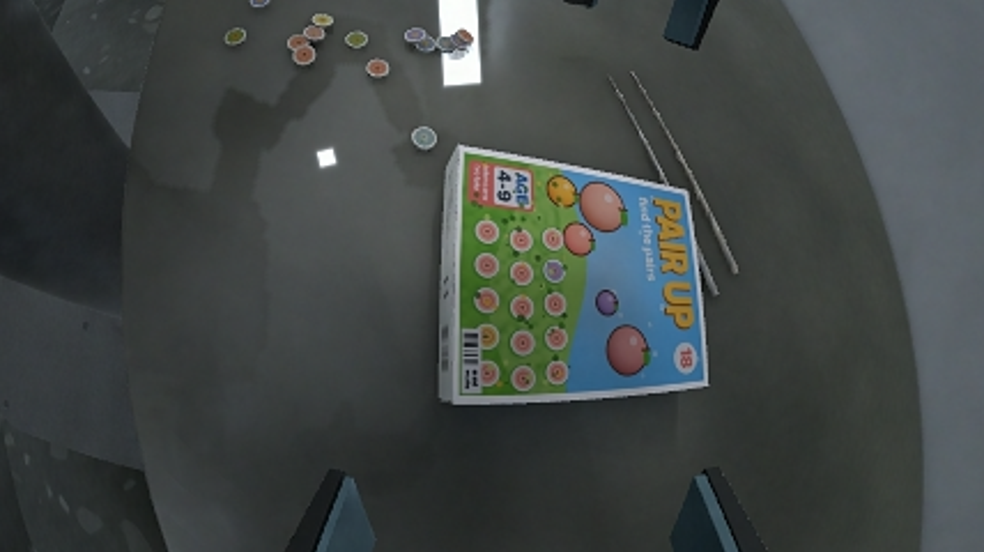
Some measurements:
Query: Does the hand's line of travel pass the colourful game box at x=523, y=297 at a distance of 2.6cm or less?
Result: Yes
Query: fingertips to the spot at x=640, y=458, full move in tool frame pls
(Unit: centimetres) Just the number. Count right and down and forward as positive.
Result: [8.8, 14.1, 15.1]
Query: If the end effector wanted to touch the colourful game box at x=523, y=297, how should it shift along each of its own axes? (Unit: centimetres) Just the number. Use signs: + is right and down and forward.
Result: [0.1, 1.1, 15.7]
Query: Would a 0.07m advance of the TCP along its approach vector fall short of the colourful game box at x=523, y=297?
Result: Yes
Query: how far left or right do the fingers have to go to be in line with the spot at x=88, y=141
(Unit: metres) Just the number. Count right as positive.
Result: -0.286
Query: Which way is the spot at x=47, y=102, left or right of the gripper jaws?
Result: left
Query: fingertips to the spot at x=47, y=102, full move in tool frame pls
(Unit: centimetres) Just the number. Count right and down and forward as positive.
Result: [-26.4, -13.0, 8.0]
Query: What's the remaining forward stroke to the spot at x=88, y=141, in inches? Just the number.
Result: 5.0
